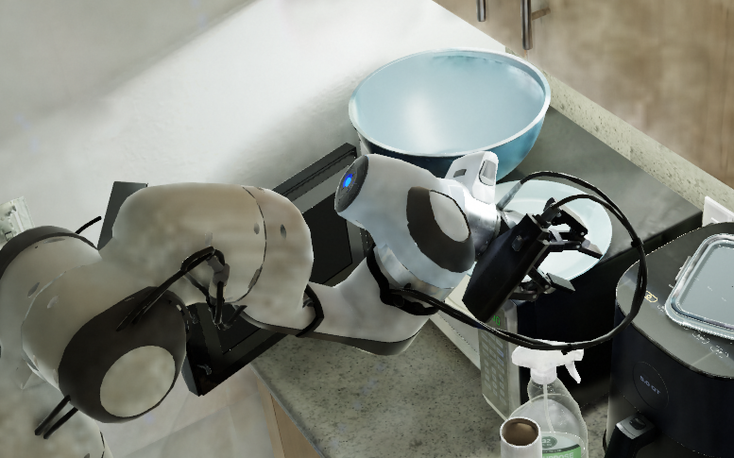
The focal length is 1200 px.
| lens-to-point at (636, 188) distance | 1.73 m |
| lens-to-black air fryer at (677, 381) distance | 1.45 m |
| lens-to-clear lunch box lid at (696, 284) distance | 1.53 m |
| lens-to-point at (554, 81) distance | 1.96 m |
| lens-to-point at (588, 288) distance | 1.62 m |
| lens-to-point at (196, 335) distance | 1.80 m |
